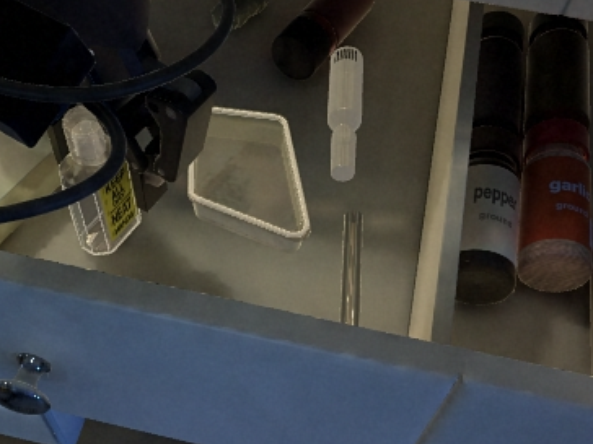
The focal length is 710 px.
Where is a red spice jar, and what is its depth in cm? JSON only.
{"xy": [559, 262], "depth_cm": 41.8}
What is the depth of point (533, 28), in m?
0.534
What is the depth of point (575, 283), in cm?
43.0
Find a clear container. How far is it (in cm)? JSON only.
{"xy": [248, 194], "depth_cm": 45.4}
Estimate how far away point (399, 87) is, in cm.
53.8
